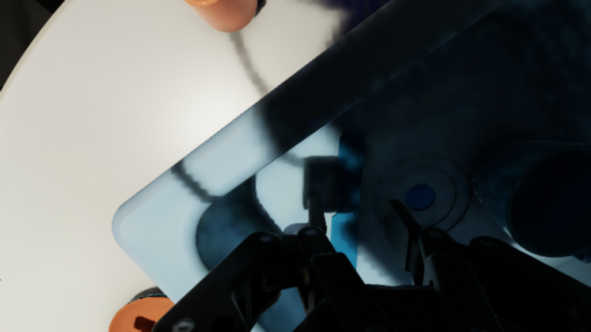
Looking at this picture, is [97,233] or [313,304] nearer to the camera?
[313,304]

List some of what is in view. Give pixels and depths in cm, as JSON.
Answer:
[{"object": "blue strip", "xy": [346, 154], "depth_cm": 17.8}]

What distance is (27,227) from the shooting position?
0.25 meters

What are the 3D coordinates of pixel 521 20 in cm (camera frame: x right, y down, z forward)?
(11.3, -7.3, 15.0)

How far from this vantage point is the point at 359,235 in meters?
0.20

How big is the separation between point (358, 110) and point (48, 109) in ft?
0.73

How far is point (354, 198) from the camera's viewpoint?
0.19 m

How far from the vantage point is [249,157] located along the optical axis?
120 mm

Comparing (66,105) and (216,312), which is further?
(66,105)

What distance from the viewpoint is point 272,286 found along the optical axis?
4.68 inches

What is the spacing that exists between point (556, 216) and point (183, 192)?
0.651 feet

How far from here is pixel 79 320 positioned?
0.27 m

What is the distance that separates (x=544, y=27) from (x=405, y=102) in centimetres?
6.9

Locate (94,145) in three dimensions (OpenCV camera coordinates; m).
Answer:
(-0.150, -0.016, 0.226)

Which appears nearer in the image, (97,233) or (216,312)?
(216,312)

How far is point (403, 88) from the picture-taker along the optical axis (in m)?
0.17

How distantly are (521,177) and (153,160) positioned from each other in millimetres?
229

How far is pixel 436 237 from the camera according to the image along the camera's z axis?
0.12 meters
